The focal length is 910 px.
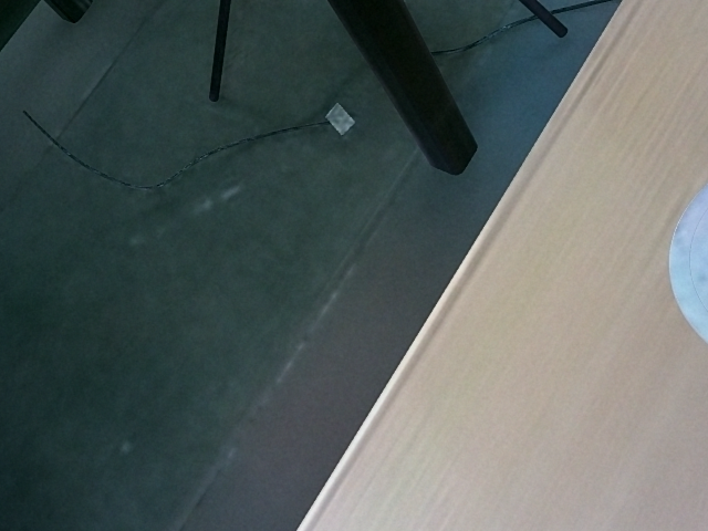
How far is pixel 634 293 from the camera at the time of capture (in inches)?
11.25

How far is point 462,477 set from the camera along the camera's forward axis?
28.1cm

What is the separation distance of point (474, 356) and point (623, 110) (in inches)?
3.99

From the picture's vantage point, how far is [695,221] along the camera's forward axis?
0.940 feet

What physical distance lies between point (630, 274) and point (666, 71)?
0.078m

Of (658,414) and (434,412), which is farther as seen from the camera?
(434,412)

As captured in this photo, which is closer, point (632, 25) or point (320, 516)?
point (320, 516)

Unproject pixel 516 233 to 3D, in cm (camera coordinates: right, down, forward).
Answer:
(5.5, -1.1, 31.1)

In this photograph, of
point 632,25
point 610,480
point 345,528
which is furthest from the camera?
point 632,25

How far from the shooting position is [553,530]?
0.264 meters

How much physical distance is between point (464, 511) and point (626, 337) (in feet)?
0.239

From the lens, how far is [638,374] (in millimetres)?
274

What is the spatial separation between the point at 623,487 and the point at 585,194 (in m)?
0.099

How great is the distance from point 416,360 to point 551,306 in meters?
0.048

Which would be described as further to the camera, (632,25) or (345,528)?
(632,25)

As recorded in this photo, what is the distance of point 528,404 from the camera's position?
283 mm

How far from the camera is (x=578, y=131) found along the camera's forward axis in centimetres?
32.0

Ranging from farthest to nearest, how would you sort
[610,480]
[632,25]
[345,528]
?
1. [632,25]
2. [345,528]
3. [610,480]

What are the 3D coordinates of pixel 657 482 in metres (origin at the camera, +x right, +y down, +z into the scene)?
(0.086, 0.062, 0.259)

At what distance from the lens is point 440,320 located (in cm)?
30.8

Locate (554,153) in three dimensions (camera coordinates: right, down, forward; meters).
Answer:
(0.070, -0.039, 0.319)

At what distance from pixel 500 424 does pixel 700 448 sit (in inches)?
2.30

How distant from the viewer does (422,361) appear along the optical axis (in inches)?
11.97
